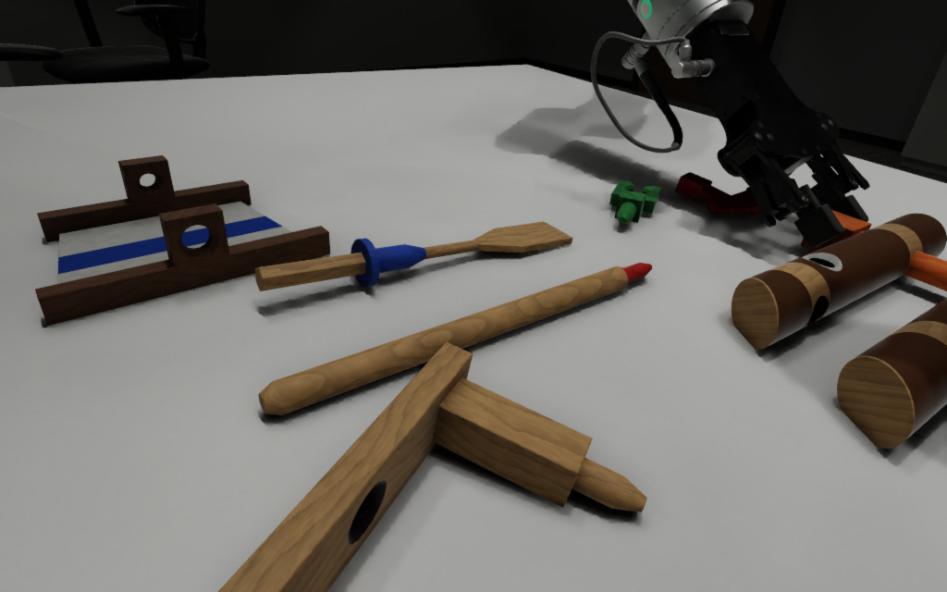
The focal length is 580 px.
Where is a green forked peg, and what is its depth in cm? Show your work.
Pixel: (647, 199)
Opposite edges: (610, 199), (654, 208)
Apparent size = sqrt((654 - 610)^2 + (208 - 199)^2) = 45 px
True size ≈ 2.8 cm
Distance = focal length * true size / apparent size = 580 * 2.8 / 45 = 36.1 cm
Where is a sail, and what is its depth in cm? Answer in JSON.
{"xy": [160, 228], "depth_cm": 31.0}
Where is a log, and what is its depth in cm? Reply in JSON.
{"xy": [758, 314], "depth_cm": 25.0}
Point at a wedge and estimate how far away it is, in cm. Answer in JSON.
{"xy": [702, 185], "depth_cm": 40.4}
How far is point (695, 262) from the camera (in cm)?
32.6
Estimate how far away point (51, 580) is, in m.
0.14
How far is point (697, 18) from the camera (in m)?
0.35
